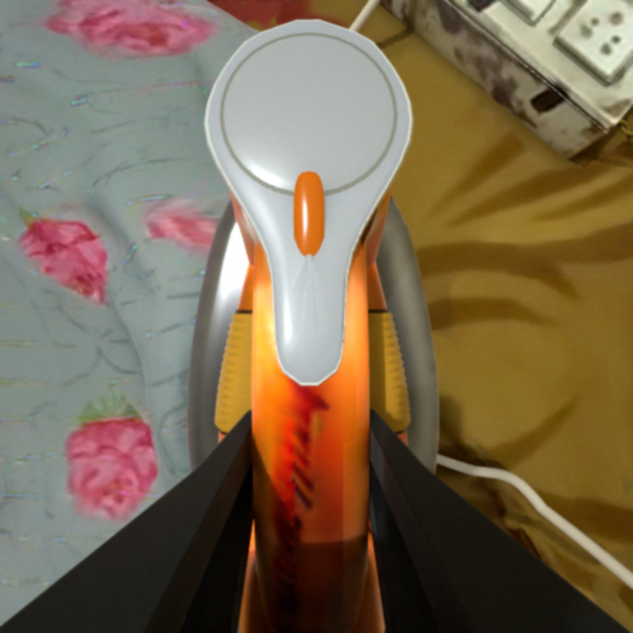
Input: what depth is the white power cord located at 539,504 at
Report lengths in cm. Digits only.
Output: 20
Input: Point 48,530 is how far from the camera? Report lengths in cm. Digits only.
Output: 26
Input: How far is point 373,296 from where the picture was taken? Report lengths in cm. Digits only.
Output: 13
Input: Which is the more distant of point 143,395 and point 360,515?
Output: point 143,395
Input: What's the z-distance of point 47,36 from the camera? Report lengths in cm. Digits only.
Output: 25
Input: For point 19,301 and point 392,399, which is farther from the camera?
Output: point 19,301
